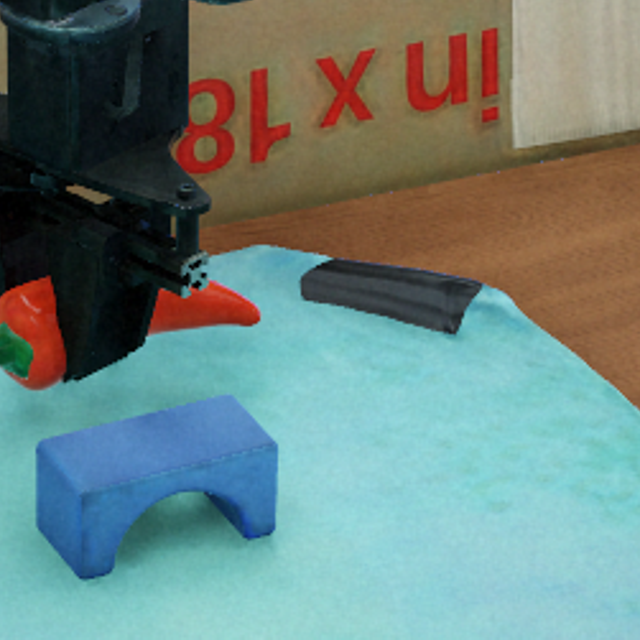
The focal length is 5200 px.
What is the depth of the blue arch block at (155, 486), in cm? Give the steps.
Real size ≈ 6.7 cm
Endpoints: (35, 516), (277, 457)
Apparent size = √((277 - 35)² + (516 - 457)²) = 249 px
Depth = focal length · real size / apparent size = 5200 · 6.7 / 249 = 139.9 cm
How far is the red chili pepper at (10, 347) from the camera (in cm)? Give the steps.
Real size ≈ 2.5 cm
Endpoints: (1, 296), (18, 384)
Apparent size = √((18 - 1)² + (384 - 296)²) = 90 px
Depth = focal length · real size / apparent size = 5200 · 2.5 / 90 = 144.4 cm
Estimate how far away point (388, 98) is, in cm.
157.7
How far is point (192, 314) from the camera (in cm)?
146.5
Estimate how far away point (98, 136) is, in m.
1.411
